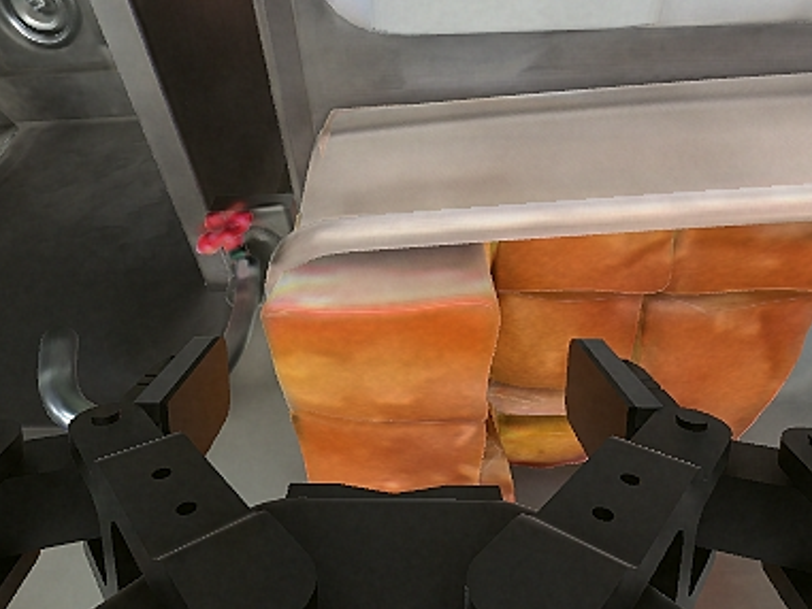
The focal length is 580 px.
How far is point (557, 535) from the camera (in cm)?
6.2
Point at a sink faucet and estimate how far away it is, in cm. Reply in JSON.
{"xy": [254, 262], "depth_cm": 47.1}
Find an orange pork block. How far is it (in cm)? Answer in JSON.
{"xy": [435, 301], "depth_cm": 19.3}
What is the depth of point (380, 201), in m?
0.22
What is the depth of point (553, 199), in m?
0.21
